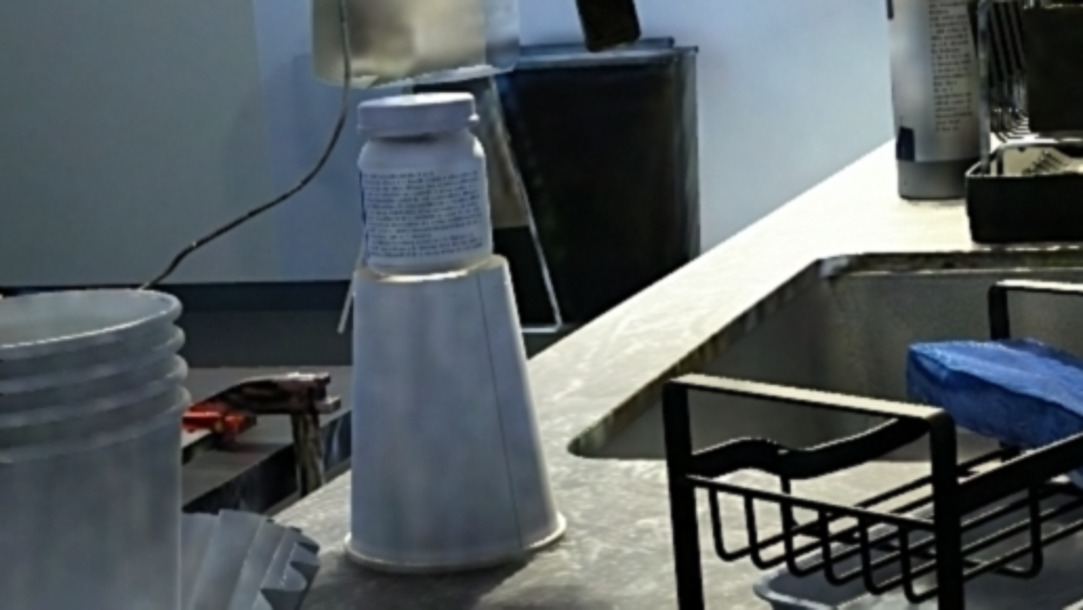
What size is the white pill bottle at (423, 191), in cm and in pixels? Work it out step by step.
True size ~ 5.3 cm
Edge pixels: (418, 134), (431, 275)
Size in pixels = sqrt((431 - 418)**2 + (275 - 134)**2) = 142 px
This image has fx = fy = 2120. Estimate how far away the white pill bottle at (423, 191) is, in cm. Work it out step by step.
Distance from the camera = focal length * true size / size in pixels = 2120 * 5.3 / 142 = 79.1 cm
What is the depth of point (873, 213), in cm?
160.2
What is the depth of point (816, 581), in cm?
70.7
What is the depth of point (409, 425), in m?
0.794
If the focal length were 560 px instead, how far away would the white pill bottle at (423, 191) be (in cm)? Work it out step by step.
Distance from the camera = focal length * true size / size in pixels = 560 * 5.3 / 142 = 20.9 cm
